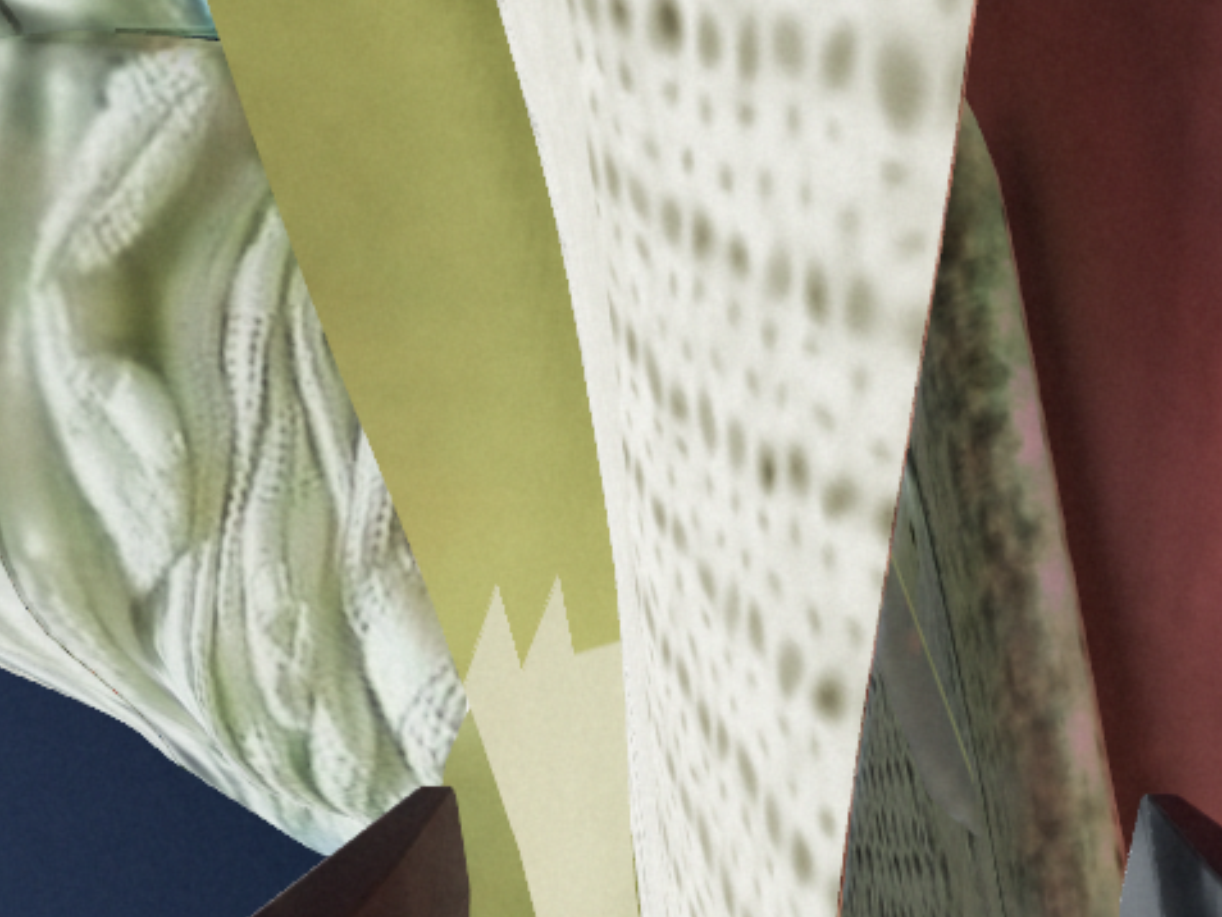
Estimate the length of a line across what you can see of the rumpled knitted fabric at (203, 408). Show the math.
True span ≈ 41.6 cm
Edge pixels: (160, 36), (246, 778)
Span in the image = sqrt((246 - 160)^2 + (778 - 36)^2) = 747 px
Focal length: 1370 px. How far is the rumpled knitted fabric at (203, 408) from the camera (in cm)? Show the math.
Distance = focal length * true span / span in the image = 1370 * 41.6 / 747 = 76.3 cm
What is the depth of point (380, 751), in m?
0.66
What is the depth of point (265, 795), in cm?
92.8
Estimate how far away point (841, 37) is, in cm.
10.4
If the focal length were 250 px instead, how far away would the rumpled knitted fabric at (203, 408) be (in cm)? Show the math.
Distance = focal length * true span / span in the image = 250 * 41.6 / 747 = 13.9 cm
